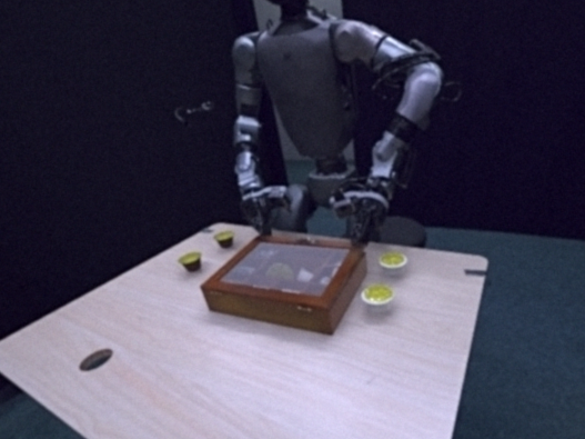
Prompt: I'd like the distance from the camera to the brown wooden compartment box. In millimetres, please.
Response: 592

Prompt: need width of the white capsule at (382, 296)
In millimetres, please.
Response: 47

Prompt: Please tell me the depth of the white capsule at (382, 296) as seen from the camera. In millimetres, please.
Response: 521

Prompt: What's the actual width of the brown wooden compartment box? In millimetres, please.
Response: 277

